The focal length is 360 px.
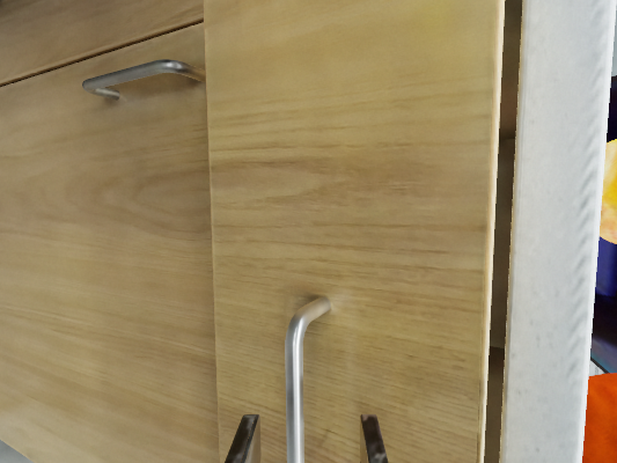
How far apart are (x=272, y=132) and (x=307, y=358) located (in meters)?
0.12

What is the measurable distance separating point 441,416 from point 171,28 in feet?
1.01

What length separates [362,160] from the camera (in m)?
0.16

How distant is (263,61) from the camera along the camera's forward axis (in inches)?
7.20

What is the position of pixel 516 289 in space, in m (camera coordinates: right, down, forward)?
(0.091, 0.025, 0.151)

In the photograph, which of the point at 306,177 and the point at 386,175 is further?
the point at 306,177

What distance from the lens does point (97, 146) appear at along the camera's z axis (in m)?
0.33

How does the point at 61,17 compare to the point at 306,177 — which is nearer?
the point at 306,177

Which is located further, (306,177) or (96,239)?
(96,239)

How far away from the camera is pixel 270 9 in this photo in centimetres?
17.8

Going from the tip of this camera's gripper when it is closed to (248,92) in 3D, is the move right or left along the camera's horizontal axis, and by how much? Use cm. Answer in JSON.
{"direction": "left", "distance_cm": 3.2}

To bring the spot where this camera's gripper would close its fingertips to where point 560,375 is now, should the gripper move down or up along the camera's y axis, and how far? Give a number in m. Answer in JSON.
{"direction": "up", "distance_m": 0.025}

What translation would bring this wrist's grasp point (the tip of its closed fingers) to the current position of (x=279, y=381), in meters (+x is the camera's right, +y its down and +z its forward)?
(-0.016, -0.004, 0.045)

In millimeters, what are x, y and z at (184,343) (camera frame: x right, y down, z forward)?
(-100, 91, 296)

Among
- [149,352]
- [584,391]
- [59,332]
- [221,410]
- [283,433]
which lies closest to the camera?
[584,391]

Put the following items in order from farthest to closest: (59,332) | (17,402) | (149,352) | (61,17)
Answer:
(17,402), (59,332), (61,17), (149,352)

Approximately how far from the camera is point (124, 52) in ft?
0.98

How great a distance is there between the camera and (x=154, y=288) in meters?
0.31

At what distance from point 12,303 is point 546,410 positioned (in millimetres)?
549

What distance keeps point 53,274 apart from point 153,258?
16.6 centimetres

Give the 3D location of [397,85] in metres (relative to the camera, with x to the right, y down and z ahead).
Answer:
(0.038, -0.062, 0.150)

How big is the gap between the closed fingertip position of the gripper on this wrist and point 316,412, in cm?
3.5

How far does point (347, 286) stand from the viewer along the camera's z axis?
17.0cm

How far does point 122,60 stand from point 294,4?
20.0 cm

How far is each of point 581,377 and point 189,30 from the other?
309 millimetres

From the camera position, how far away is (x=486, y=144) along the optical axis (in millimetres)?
135

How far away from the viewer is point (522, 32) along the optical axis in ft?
0.47
